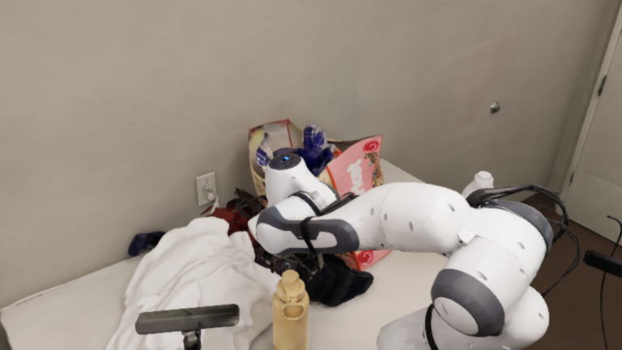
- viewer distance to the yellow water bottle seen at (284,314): 4 feet
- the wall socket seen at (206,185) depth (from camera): 6 feet
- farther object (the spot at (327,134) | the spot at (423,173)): the spot at (423,173)
